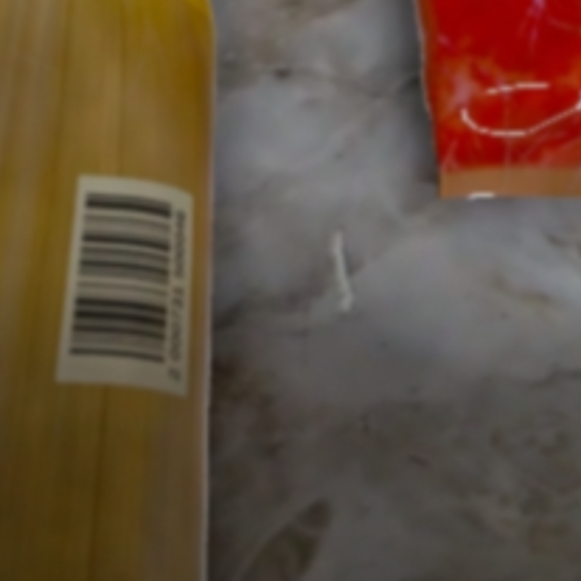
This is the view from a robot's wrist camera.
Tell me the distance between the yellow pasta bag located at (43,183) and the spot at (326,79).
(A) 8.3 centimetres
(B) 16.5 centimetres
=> (A) 8.3 centimetres
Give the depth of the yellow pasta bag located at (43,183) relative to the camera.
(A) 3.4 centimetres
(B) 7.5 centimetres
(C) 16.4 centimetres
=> (C) 16.4 centimetres
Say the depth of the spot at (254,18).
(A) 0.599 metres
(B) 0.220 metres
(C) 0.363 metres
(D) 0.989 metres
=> (B) 0.220 metres
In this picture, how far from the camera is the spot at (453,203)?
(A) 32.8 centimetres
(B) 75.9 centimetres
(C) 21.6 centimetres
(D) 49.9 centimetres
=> (C) 21.6 centimetres
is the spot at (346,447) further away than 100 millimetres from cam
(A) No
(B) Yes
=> (B) Yes
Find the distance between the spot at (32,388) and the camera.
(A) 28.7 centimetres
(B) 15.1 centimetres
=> (B) 15.1 centimetres
